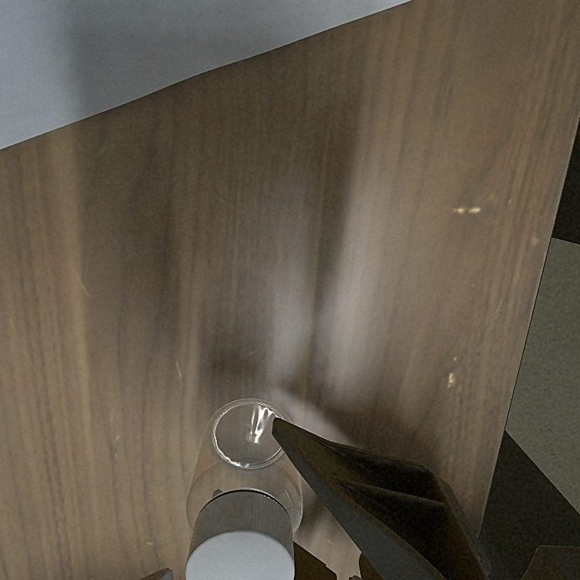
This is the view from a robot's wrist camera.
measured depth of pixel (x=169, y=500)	22.8 centimetres
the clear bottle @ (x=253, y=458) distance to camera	16.5 centimetres
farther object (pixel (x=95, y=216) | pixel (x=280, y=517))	pixel (x=95, y=216)
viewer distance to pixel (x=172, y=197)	18.3 centimetres
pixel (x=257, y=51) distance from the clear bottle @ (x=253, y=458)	16.0 centimetres
